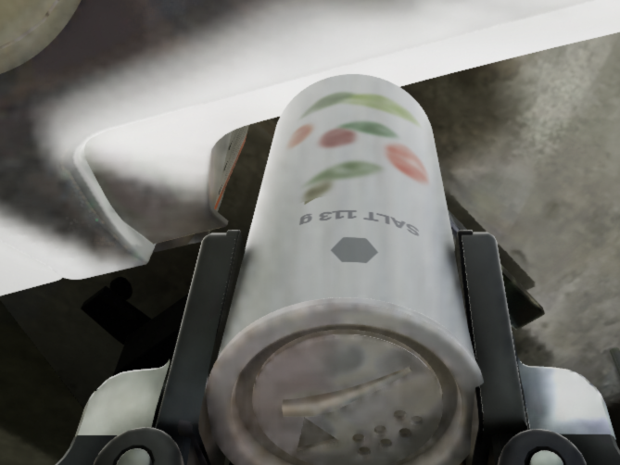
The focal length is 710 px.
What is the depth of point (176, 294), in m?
1.56
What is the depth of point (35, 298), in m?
1.56
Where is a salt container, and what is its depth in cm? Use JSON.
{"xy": [334, 383], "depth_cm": 10.6}
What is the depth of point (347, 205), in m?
0.12
